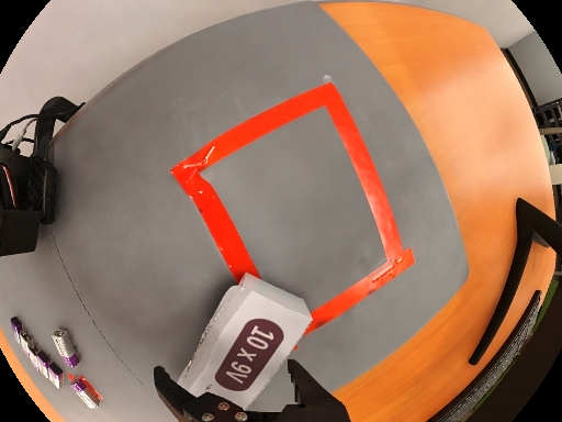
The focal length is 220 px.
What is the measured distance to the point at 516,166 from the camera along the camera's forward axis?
211mm

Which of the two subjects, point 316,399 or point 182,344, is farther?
point 182,344

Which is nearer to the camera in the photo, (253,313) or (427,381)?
(253,313)

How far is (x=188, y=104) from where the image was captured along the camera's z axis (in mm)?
159

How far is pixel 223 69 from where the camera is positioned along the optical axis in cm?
16.2

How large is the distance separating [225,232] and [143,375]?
190 mm

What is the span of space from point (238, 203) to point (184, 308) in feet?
0.33

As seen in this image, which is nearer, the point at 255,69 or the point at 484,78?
the point at 255,69

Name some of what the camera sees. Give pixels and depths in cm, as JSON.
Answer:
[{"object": "white open box", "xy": [224, 361], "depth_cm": 12.1}]

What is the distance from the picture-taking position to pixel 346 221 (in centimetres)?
17.1

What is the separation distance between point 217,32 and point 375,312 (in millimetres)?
319

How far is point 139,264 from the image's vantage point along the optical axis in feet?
0.50

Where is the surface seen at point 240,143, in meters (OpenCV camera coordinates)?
(-0.032, -0.053, 0.163)

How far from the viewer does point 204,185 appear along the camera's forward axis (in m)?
0.16

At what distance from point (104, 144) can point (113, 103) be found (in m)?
0.04

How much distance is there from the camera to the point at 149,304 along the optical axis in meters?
0.15

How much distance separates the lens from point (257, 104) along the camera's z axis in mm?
165

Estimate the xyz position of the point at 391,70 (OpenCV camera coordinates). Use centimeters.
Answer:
(12.3, -15.6, 18.2)
